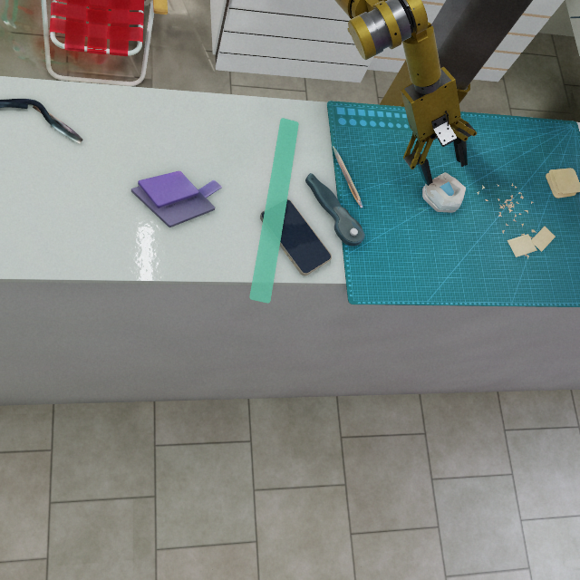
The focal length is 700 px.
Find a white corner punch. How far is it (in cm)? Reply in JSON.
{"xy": [447, 187], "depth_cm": 141.3}
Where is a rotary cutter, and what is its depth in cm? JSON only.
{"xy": [343, 224], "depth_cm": 133.7}
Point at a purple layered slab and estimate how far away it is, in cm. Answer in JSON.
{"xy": [174, 197], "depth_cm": 127.0}
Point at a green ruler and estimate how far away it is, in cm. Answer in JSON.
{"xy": [264, 251], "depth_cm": 128.7}
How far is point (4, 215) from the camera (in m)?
1.209
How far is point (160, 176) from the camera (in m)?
1.279
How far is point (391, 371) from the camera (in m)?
2.055
